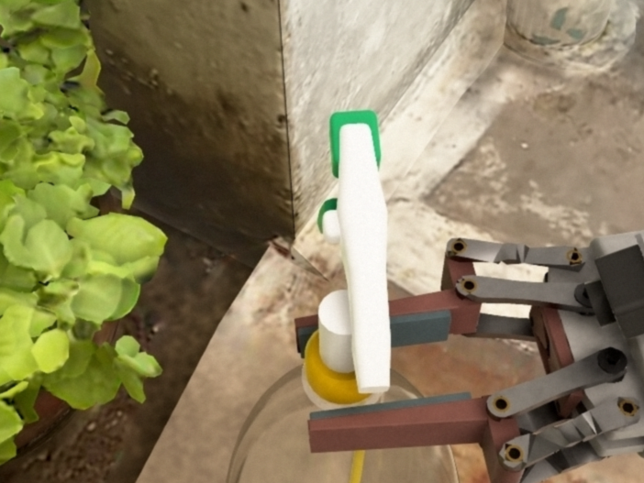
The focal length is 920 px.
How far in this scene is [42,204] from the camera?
0.538 meters

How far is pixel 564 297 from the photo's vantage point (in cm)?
35.2

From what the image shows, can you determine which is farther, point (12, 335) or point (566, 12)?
point (566, 12)

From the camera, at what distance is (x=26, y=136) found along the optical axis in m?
0.556

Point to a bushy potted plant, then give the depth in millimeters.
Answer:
[27, 176], 544 millimeters

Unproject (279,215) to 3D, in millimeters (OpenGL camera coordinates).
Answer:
(-36, 22, -776)

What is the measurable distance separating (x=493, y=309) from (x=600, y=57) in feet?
1.118

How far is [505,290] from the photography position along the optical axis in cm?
35.4

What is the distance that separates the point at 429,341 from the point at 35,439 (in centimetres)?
43.1

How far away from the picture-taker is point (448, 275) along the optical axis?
370mm

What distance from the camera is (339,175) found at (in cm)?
31.5

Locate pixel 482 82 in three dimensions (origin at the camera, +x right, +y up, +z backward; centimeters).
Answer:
(16.5, 16.5, -94.3)

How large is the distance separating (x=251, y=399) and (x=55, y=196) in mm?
269

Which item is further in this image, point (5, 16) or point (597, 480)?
point (597, 480)

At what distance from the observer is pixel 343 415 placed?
33.2 cm

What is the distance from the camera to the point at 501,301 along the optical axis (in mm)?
355

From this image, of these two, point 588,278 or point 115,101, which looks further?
point 115,101

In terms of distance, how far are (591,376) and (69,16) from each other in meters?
0.451
